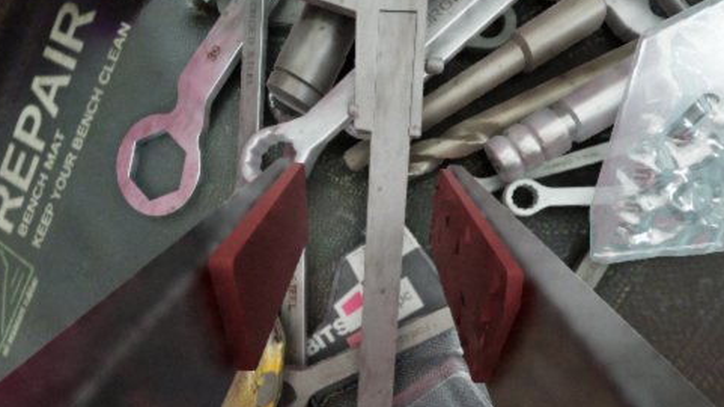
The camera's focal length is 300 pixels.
Is the large hex ring wrench near (222, 42) leftward or rightward of the gripper?
Answer:
Left, I think.
Is the small combination wrench near (577, 193) leftward or rightward of the gripper?
Answer:
Right, I think.
Is the metal tool shaft near (526, 39) leftward or rightward of the gripper?
Answer:
Right, I think.
Is the point at (319, 142) leftward or rightward of the gripper?
Answer:
Left, I think.
Is the point at (712, 270) leftward or rightward of the gripper?
Answer:
Right, I think.
my fingertips and the steel caliper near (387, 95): how far apart? A rough figure will do.
Answer:
That's about 6 cm.
